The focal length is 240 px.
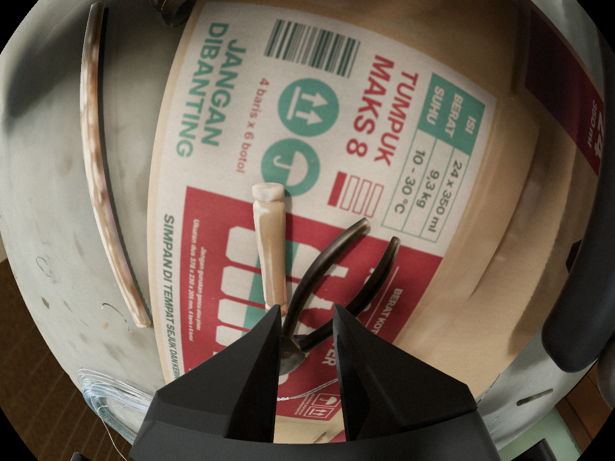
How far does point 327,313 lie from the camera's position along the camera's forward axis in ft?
0.536

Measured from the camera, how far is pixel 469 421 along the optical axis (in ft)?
0.096

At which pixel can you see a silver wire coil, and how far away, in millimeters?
[94, 388], 226 millimeters

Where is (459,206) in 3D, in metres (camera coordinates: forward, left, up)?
(0.135, -0.097, 0.016)

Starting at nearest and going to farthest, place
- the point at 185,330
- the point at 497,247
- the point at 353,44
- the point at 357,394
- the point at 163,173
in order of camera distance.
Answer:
the point at 357,394
the point at 353,44
the point at 163,173
the point at 497,247
the point at 185,330

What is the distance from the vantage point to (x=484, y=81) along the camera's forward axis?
0.104 metres

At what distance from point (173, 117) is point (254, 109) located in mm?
48

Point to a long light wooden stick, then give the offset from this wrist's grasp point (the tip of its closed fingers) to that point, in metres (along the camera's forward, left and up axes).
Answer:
(90, 132), offset (-0.004, 0.144, 0.106)

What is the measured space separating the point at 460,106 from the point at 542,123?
0.087 metres

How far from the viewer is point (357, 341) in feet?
0.224

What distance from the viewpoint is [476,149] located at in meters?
0.121

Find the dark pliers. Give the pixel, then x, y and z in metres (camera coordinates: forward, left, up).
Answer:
(288,358), at (0.167, 0.014, -0.096)

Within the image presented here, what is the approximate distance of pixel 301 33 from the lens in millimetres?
99

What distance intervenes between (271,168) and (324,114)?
4.0 cm

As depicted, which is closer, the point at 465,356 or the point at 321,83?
the point at 321,83

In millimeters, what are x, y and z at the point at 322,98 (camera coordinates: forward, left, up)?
(113, -8, 68)

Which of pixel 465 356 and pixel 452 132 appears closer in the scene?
pixel 452 132

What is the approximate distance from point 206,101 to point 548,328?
0.304 metres

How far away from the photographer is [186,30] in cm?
9.3

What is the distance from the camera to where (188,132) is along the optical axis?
11.7cm
